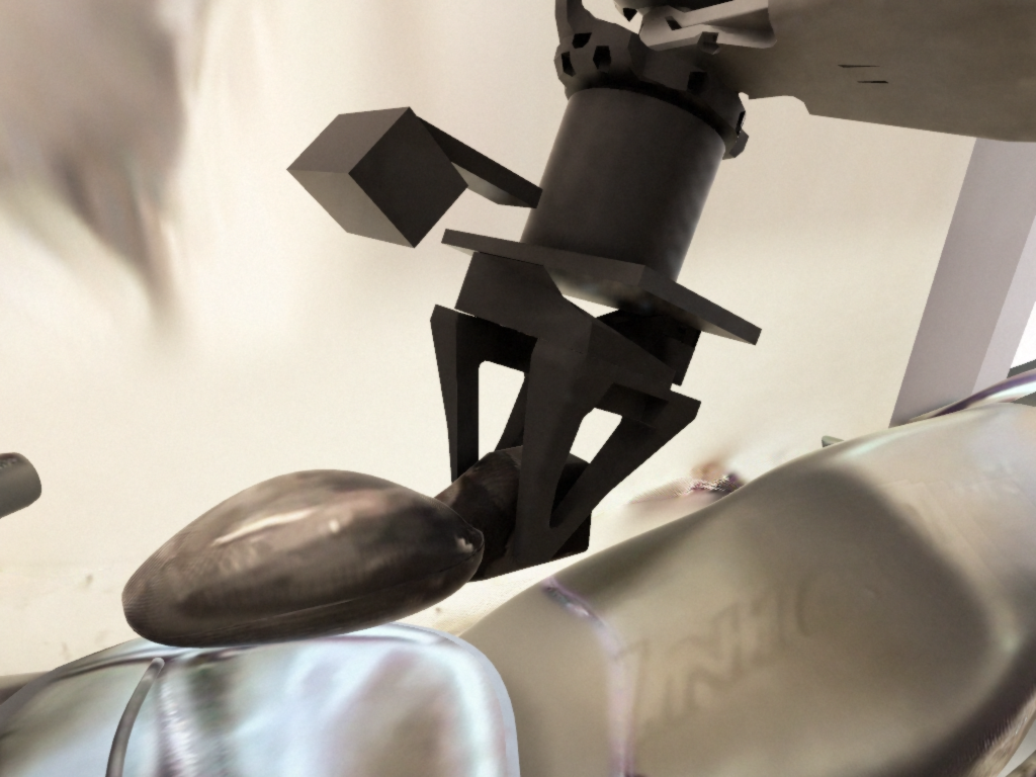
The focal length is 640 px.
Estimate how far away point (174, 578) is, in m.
0.16
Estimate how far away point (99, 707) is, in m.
0.33
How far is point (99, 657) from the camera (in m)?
0.35
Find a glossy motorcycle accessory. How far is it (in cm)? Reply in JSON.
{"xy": [251, 587], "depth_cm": 16.4}
